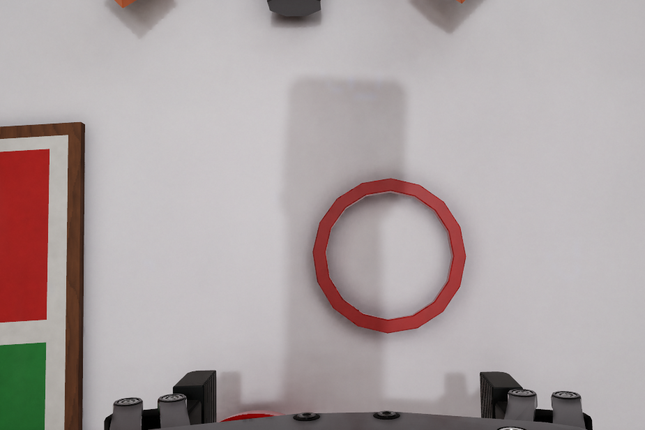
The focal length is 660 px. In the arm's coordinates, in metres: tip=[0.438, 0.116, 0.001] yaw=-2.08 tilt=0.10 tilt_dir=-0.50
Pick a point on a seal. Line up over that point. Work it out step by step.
Seal: at (321, 254)
Spot straight below the gripper: (348, 370)
Gap right in the picture ≈ -0.010 m
Gap up in the picture ≈ 0.043 m
Picture right, in the arm's axes = (cos(yaw), sin(yaw)) = (cos(-2.08), sin(-2.08)) = (-0.487, -0.873)
Picture up, in the arm's axes = (-sin(yaw), cos(yaw)) = (0.873, -0.487)
Move = gap right × picture right + gap up × picture up = -0.010 × (-0.487, -0.873) + 0.043 × (0.873, -0.487) = (0.042, -0.012) m
Goal = tip + move = (0.438, 0.116) + (0.042, -0.012) = (0.480, 0.104) m
Length of the move = √(0.042² + (-0.012)²) = 0.044 m
Lined up before moving (within 0.02 m)? 0.044 ≥ 0.02, so no
